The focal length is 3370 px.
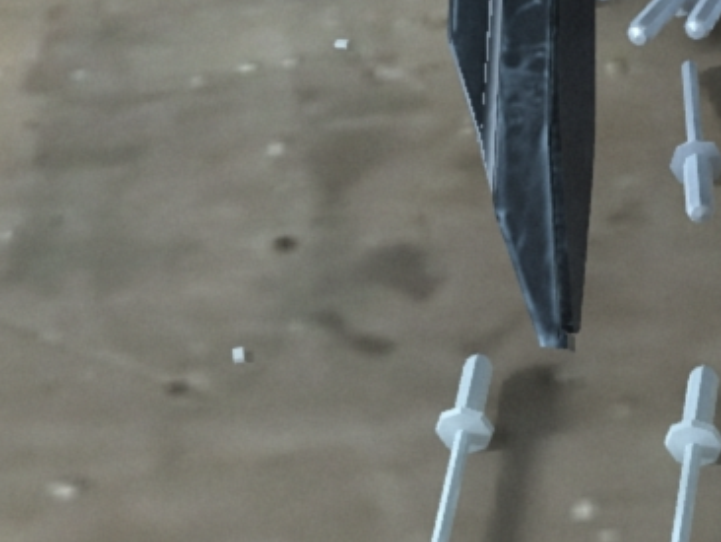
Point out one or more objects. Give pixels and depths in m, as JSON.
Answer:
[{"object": "silver rivet", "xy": [704, 440], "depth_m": 0.428}]

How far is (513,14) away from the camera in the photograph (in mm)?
419

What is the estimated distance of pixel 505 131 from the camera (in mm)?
418

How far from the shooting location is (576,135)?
0.429 meters

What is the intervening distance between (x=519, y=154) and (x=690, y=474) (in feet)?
0.151

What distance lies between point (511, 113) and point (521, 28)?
0.011m

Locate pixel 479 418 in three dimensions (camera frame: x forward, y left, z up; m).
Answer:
(0.436, -0.015, -0.019)

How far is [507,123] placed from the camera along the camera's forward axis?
41.8cm

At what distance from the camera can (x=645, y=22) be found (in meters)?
0.496

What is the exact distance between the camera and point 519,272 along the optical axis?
1.388ft

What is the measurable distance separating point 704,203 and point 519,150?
0.169 ft

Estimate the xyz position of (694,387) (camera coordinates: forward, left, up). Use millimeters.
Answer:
(436, -43, -15)

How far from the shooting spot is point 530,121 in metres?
0.417

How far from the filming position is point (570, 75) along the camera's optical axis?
0.425 meters
